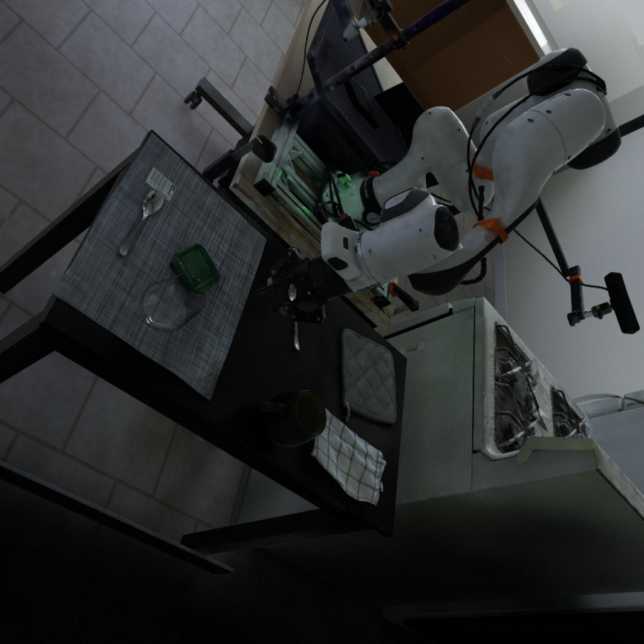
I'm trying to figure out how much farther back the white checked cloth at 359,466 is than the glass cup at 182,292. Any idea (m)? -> That's about 0.26 meters.
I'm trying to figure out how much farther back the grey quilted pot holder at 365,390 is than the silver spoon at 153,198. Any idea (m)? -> That's about 0.32 meters.
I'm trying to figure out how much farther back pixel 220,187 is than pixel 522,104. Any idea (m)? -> That's about 1.06 meters.
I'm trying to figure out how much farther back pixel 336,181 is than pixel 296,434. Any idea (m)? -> That's about 0.48 meters.
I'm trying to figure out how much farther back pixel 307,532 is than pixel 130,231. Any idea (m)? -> That's about 0.41 meters.
